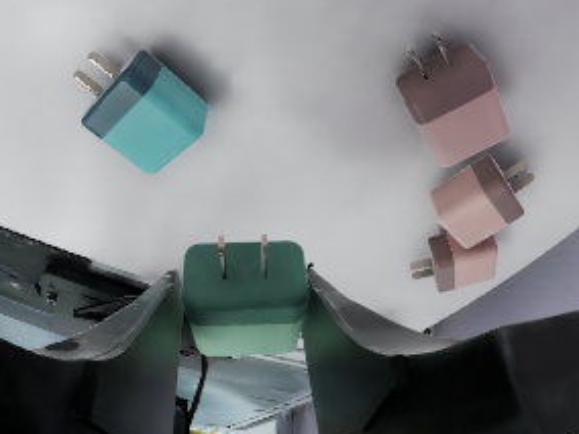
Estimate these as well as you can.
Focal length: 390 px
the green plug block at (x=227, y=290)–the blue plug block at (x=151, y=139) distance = 8.3 cm.
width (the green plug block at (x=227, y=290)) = 4.0 cm.
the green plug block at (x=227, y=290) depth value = 11.9 cm.
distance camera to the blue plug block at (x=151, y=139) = 16.4 cm.
